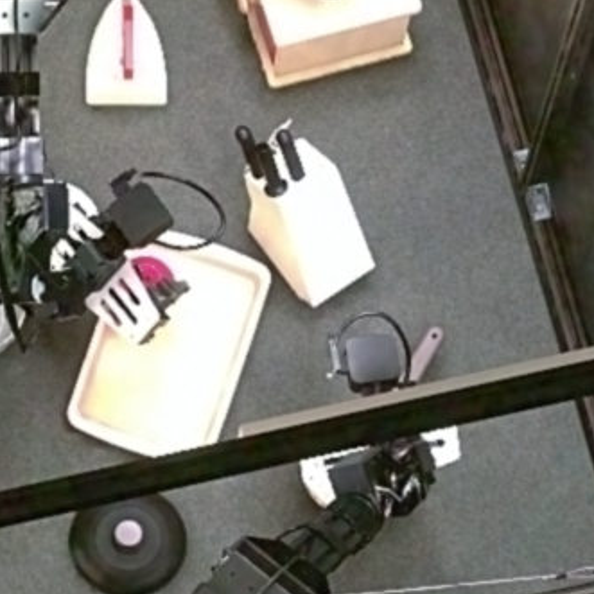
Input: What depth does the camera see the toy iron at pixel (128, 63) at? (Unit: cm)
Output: The toy iron at pixel (128, 63) sits about 455 centimeters away.
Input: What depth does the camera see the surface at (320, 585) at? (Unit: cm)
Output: The surface at (320, 585) sits about 401 centimeters away.
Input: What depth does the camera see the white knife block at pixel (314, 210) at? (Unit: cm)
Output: The white knife block at pixel (314, 210) sits about 447 centimeters away.
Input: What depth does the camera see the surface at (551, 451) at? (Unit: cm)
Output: The surface at (551, 451) sits about 452 centimeters away.
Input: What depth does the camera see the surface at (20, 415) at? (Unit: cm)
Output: The surface at (20, 415) sits about 449 centimeters away.
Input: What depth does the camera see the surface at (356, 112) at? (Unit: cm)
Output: The surface at (356, 112) sits about 463 centimeters away.
